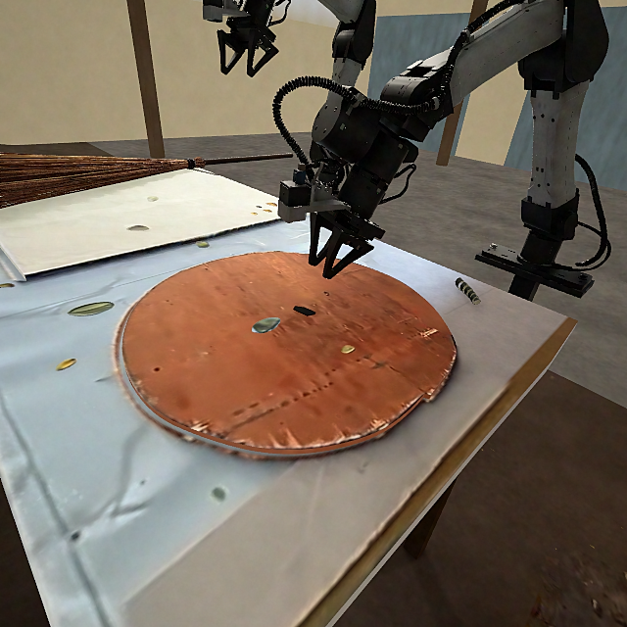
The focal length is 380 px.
By what amount is the cream-white board at (190, 195) deeper than the fallen leaf at (93, 310)? 48.8 cm
Distance from the round copper-orange disk at (272, 376) to the fallen leaf at (93, 310)? 30.9 cm
Is it the case that point (272, 275) is closer to the camera than the round copper-orange disk at (272, 376)? Reply YES or NO. NO
